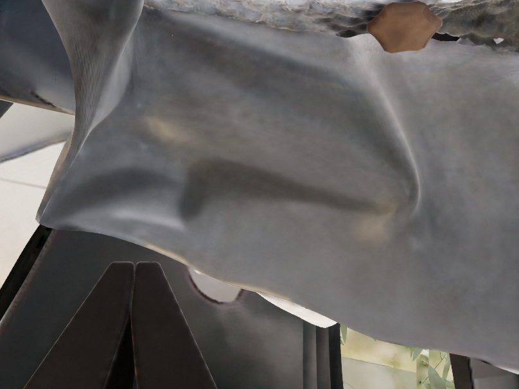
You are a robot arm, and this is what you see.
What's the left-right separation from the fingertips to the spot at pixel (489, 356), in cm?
9.9 to the right

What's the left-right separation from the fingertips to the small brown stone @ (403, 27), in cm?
7.8 to the right

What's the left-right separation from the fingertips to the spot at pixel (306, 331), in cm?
7.7 to the right

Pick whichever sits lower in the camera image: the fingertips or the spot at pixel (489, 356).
the spot at pixel (489, 356)

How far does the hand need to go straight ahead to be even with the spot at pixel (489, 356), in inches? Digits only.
1.9

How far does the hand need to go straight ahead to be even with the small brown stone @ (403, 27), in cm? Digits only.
12.6

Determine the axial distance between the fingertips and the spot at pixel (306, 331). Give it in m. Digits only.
0.194

